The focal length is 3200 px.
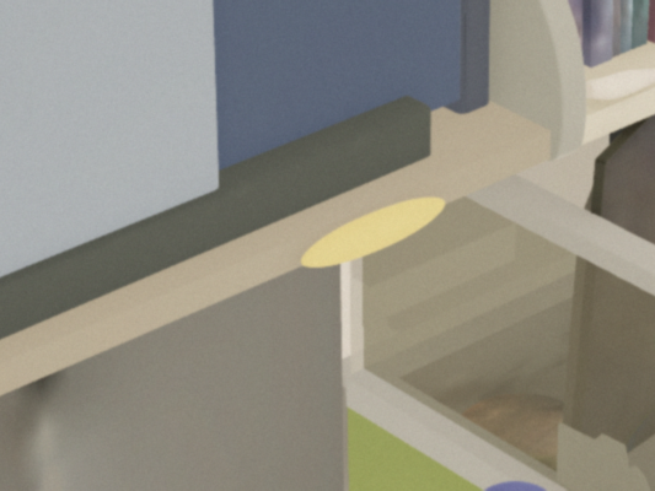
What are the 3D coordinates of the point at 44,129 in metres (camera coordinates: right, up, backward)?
(-0.192, 0.079, -2.175)

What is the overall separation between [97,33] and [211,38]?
0.105 meters

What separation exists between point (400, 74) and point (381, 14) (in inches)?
2.31

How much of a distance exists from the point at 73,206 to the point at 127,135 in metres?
0.063

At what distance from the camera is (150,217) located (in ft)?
7.447

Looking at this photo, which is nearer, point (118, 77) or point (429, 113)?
point (118, 77)

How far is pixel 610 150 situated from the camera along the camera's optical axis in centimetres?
250.2

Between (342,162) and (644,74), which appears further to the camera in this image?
(644,74)

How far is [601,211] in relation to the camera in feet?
8.238

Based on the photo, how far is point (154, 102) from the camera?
87.90 inches

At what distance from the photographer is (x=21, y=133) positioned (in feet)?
7.096

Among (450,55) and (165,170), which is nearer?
(165,170)

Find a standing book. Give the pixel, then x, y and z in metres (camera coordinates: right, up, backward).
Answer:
(642, 14), at (0.254, 0.187, -2.586)

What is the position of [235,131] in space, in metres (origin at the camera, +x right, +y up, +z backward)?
(-0.067, 0.083, -2.328)

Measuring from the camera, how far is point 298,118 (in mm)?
2365

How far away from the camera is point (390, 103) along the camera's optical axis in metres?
2.421

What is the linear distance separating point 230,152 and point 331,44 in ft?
0.368

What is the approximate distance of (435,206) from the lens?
238.1 cm
